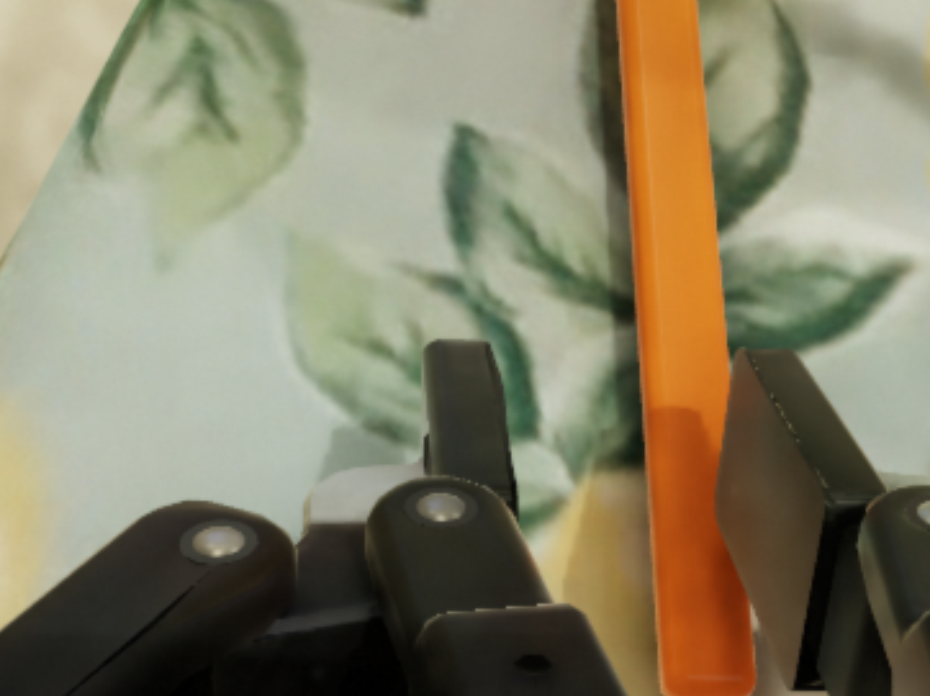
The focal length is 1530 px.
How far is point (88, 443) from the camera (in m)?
0.20
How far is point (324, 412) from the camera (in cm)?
20.2
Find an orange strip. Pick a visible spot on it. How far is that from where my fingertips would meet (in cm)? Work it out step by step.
Where the fingertips would meet: pixel (602, 420), depth ≈ 17.4 cm
Orange strip: pixel (684, 401), depth ≈ 19.1 cm
Ahead = object depth − fingertip depth = 19.1 − 17.4 = 1.7 cm
Right of the fingertips ≈ 1.3 cm
Down from the fingertips ≈ -0.3 cm
Straight-line distance = √(ahead² + right² + down²) = √(1.7² + 1.3² + (-0.3)²) = 2.2 cm
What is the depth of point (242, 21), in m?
0.23
